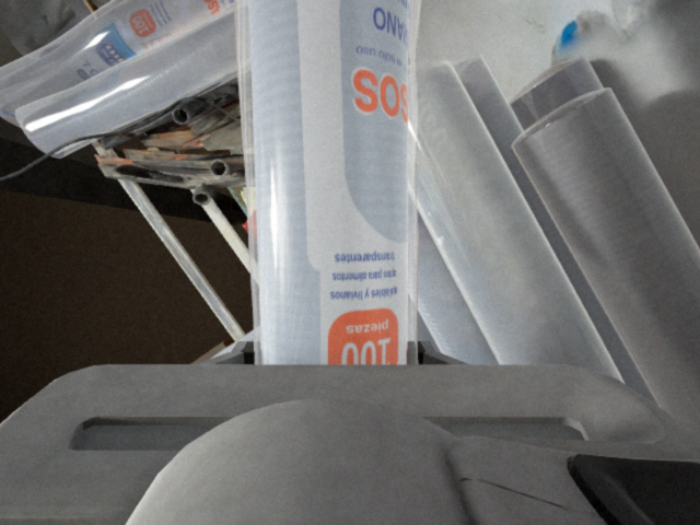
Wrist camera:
From the viewpoint of this photo, the spot at pixel (304, 374) is fifteen centimetres away.
In camera coordinates, the spot at pixel (279, 433) has a depth of seven centimetres.
Seen from the camera, the spot at pixel (188, 487) lies at a depth of six centimetres.
Looking at the spot at pixel (95, 524) and the spot at pixel (284, 469), the one further back is the spot at pixel (95, 524).
